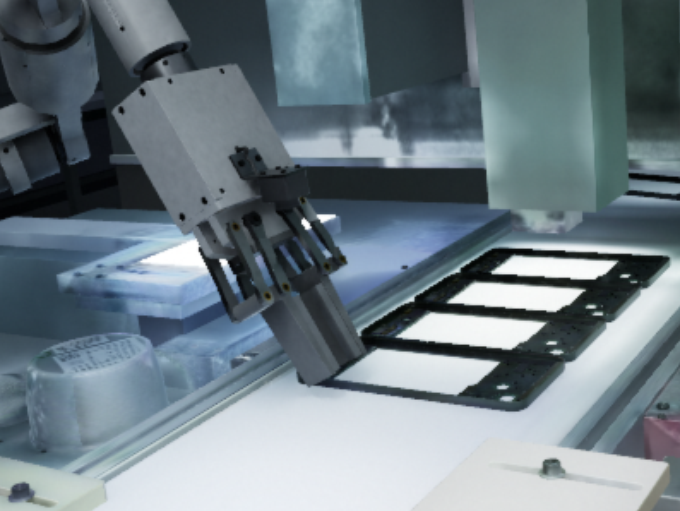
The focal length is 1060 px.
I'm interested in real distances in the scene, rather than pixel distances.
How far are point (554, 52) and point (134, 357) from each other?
0.42 metres

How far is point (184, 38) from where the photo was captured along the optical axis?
2.319 feet

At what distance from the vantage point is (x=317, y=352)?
26.91 inches

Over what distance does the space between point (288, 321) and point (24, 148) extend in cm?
37.7

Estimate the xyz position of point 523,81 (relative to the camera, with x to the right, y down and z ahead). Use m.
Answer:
(0.133, -0.127, 0.759)

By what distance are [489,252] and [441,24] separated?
0.28m

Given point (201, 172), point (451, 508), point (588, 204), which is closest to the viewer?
point (451, 508)

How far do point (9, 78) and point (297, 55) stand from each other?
11.01 inches

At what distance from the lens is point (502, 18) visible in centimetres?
75.4

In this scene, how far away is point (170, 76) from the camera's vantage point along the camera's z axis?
0.69 metres

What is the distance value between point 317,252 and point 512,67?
19.9cm

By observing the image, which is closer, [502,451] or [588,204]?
[502,451]

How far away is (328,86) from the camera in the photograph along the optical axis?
694 mm

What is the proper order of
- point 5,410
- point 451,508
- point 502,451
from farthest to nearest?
1. point 5,410
2. point 502,451
3. point 451,508

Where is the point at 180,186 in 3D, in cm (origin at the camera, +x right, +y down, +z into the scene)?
(-10.0, -4.4, 67.8)

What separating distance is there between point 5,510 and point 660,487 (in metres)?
0.34

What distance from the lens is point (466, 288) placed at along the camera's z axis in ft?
2.93

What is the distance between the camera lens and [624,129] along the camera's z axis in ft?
2.61

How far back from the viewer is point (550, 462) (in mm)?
541

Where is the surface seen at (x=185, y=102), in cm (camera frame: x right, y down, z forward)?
(-9.8, -9.8, 68.6)

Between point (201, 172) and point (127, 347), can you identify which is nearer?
point (201, 172)

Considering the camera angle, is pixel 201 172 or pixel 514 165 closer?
pixel 201 172

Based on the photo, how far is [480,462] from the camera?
56.2cm
